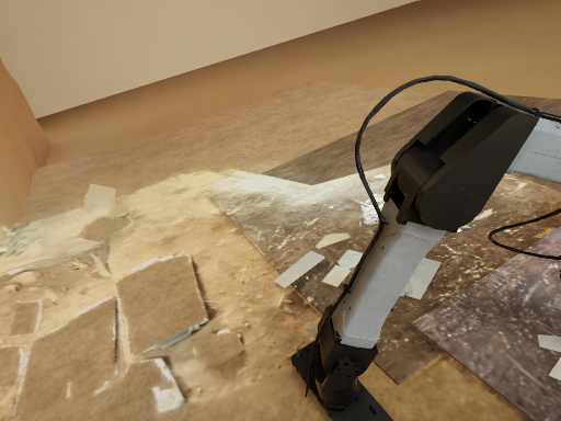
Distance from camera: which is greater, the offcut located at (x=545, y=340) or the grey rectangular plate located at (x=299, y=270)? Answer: The grey rectangular plate
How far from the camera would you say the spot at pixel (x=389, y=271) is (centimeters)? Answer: Roughly 39.5 centimetres
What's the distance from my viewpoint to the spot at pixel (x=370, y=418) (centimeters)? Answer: Roughly 49.6 centimetres
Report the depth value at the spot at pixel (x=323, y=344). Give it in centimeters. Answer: Roughly 47.3 centimetres
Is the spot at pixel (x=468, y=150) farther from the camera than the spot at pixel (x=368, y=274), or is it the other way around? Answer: The spot at pixel (x=368, y=274)
